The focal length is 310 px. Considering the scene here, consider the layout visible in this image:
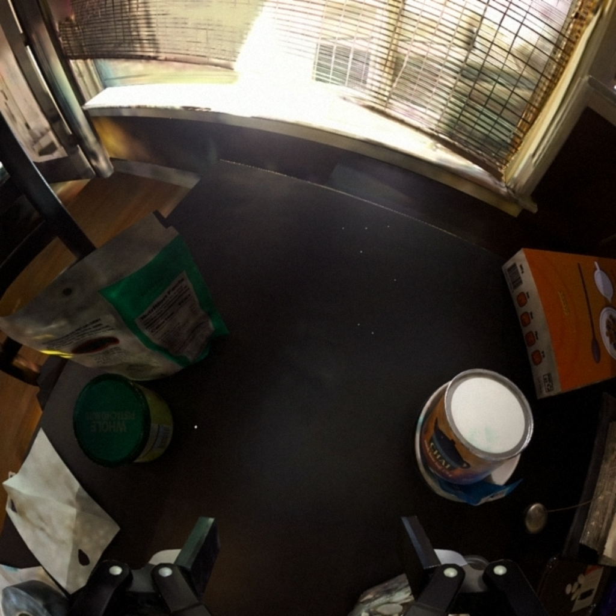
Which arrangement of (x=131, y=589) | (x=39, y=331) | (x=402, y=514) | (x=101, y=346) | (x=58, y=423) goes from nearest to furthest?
1. (x=131, y=589)
2. (x=39, y=331)
3. (x=101, y=346)
4. (x=402, y=514)
5. (x=58, y=423)

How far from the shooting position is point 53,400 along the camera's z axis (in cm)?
28.5

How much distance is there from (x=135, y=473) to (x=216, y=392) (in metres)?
0.135

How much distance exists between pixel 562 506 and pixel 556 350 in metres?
0.208

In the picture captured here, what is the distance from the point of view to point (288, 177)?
0.443 m

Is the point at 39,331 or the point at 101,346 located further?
the point at 101,346

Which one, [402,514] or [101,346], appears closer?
[101,346]

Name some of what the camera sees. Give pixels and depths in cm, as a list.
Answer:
- small can [451, 467]: 20.5 cm
- green round lid [109, 415]: 22.5 cm
- blue snack packet [486, 491]: 19.8 cm
- white napkin [57, 523]: 21.0 cm

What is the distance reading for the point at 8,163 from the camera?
1.039 feet

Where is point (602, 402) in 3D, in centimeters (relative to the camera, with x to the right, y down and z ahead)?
(38.3, 12.3, 25.2)

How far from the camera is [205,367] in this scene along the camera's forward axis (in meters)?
0.314

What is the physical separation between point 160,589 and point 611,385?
1.876ft

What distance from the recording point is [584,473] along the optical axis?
246mm

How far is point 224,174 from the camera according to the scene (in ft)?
1.466

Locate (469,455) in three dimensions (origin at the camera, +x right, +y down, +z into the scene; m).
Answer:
(0.118, 0.108, 0.184)

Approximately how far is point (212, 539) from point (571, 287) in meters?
0.468

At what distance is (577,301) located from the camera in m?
0.299

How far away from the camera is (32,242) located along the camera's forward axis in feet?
1.464
